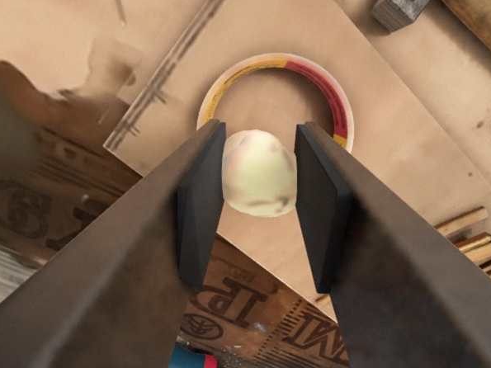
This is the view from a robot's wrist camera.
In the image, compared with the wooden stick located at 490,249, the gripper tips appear higher.
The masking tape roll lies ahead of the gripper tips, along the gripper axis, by 4.5cm.
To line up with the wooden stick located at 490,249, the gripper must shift right.
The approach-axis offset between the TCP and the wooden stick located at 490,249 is 3.0cm.
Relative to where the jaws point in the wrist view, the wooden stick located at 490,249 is 8.0cm down.
